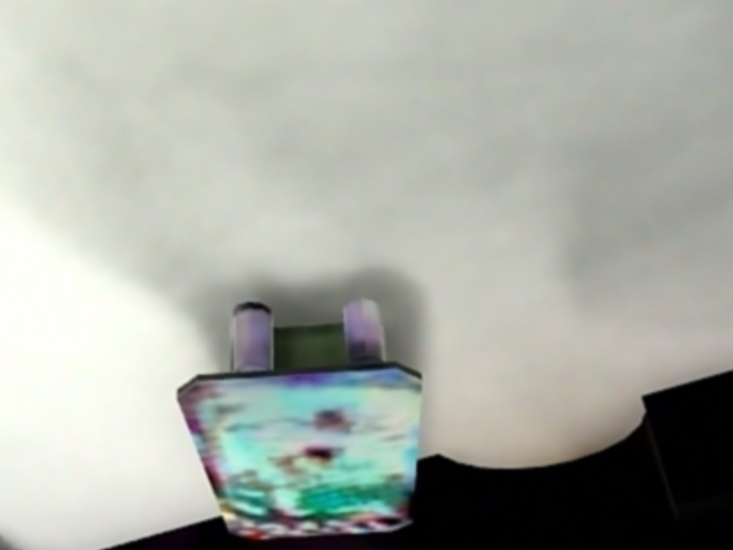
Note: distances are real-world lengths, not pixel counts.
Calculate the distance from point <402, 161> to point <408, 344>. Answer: Just about 2 inches.
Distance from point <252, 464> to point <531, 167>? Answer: I get 3 inches.
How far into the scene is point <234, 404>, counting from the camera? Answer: That's 5 inches.
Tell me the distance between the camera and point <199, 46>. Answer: 4 inches or so.
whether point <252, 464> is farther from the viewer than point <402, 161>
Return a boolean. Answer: true
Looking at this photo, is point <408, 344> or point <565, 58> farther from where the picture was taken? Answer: I think point <408, 344>.
